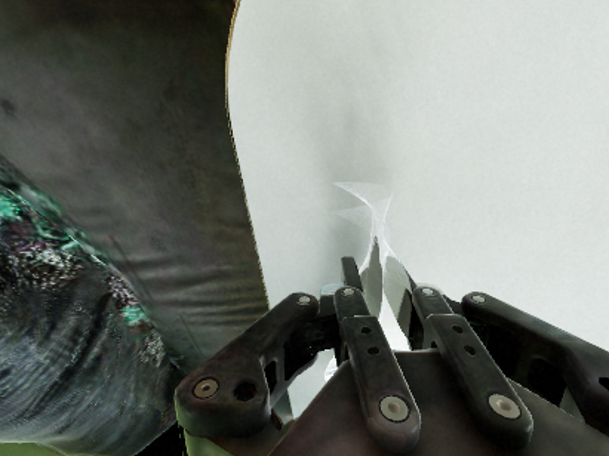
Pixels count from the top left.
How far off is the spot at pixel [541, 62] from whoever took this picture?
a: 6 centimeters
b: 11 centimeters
b: 11 centimeters
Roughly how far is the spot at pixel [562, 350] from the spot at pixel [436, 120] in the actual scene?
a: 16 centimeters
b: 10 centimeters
b: 10 centimeters
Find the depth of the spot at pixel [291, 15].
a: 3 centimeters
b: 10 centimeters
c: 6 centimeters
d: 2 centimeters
b: 10 centimeters
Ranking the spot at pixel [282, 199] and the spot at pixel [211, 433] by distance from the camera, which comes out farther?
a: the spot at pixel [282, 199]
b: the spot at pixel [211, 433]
a: the spot at pixel [282, 199]
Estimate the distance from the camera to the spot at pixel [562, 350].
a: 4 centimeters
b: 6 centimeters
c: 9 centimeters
c: 9 centimeters
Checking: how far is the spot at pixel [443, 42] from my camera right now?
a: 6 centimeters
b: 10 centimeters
b: 10 centimeters
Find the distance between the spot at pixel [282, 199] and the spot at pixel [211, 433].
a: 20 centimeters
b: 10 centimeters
b: 10 centimeters
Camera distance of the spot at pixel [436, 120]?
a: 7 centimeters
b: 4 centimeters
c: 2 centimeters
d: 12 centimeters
d: 12 centimeters
